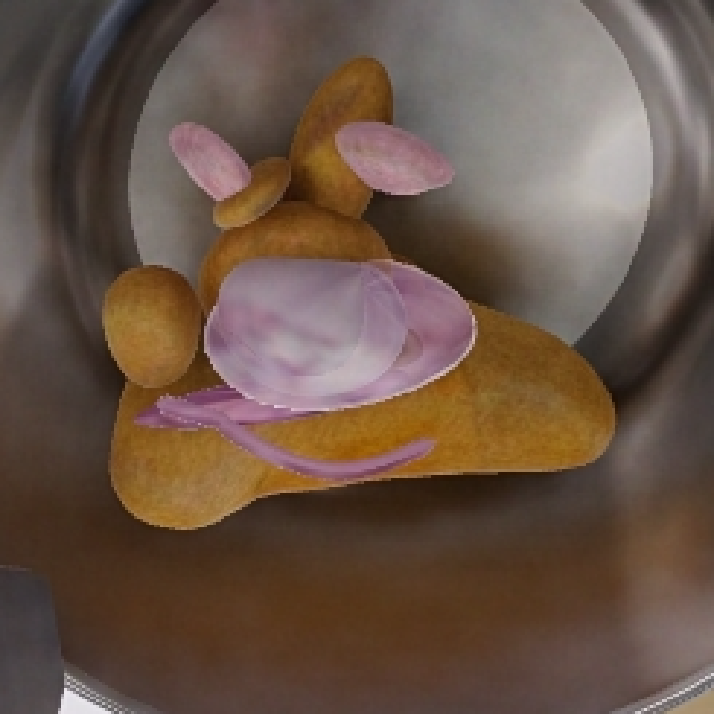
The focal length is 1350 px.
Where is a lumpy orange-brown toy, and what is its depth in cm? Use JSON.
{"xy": [322, 365], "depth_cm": 14.0}
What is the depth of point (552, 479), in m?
0.19
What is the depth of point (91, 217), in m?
0.17
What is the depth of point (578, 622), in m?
0.18
